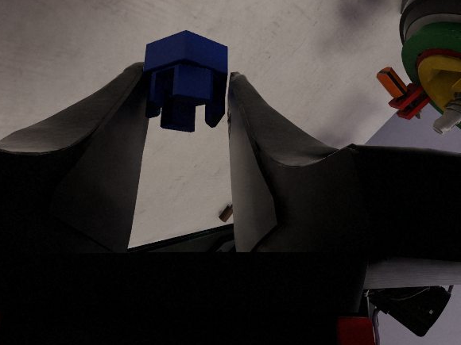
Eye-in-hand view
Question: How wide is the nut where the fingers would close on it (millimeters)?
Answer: 29

